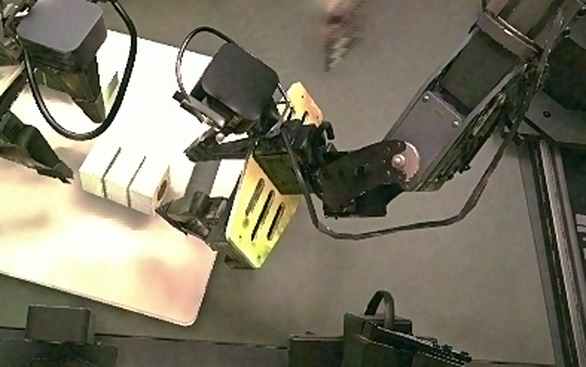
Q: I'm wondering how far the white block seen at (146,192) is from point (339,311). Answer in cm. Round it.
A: 19 centimetres
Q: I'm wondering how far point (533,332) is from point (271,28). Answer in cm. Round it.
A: 39 centimetres
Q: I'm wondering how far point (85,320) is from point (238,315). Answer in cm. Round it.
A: 13 centimetres
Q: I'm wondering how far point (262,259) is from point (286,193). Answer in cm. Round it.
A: 5 centimetres
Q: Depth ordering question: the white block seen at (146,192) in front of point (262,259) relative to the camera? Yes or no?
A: no
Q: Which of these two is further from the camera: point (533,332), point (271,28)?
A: point (271,28)
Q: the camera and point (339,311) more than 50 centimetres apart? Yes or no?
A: yes
